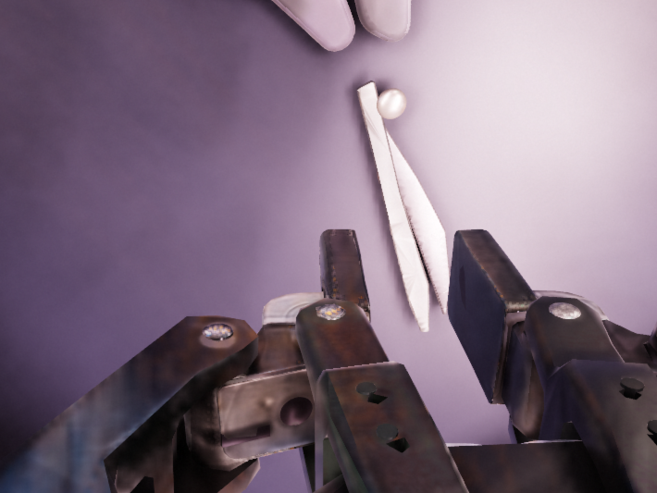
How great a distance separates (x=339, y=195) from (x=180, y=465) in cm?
14.0

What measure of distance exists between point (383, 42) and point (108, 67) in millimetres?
83

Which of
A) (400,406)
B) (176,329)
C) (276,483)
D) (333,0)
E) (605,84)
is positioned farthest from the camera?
(276,483)

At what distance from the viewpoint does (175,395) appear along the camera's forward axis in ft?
0.315

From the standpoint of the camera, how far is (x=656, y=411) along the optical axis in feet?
0.287

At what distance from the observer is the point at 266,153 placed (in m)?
0.234

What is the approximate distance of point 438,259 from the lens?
24.8 cm

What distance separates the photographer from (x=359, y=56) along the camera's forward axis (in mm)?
224

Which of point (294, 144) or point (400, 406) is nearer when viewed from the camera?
point (400, 406)

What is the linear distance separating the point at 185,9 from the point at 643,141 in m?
0.151

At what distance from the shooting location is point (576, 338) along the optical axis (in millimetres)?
114

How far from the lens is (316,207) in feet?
0.797

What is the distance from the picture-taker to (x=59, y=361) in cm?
26.0

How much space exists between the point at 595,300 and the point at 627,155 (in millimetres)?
54

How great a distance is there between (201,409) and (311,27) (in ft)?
0.437

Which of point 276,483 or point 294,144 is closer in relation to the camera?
point 294,144

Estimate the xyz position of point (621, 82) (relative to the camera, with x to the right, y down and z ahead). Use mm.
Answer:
(91, -51, 233)

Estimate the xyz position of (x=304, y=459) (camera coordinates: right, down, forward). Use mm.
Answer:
(-4, 35, 119)

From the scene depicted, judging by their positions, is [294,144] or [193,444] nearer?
[193,444]

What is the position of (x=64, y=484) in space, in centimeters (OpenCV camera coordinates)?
(-3.0, 2.7, 7.9)

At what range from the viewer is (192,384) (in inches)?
3.92

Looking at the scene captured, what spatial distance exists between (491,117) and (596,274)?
0.235ft

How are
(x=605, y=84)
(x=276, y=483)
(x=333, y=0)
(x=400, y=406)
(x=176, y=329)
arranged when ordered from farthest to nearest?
(x=276, y=483) > (x=605, y=84) > (x=333, y=0) > (x=176, y=329) > (x=400, y=406)
